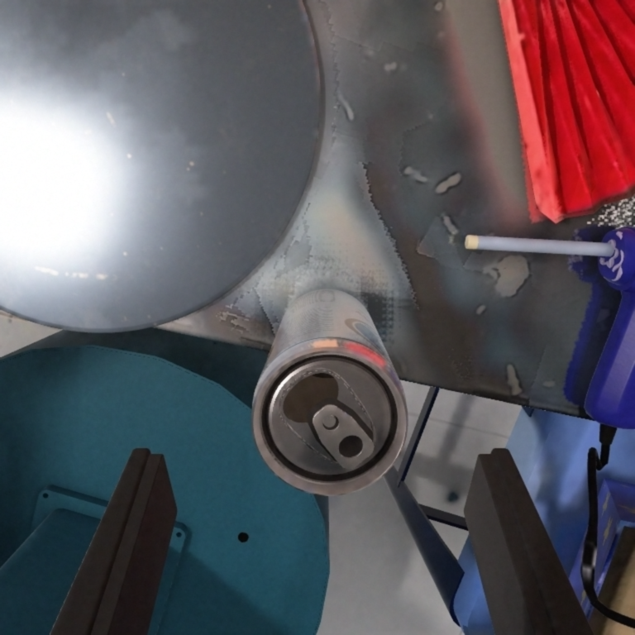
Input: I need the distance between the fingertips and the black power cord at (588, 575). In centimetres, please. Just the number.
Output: 21.1
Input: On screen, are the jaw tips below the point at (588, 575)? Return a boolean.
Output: False
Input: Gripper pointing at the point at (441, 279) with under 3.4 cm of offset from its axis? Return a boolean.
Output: False
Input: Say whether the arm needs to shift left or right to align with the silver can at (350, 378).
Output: right
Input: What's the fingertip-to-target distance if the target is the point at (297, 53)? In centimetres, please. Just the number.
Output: 22.7
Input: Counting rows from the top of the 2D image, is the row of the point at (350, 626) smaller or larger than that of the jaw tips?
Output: Larger
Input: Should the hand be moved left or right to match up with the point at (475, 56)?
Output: right
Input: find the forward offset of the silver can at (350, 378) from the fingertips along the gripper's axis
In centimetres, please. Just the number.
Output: 4.9
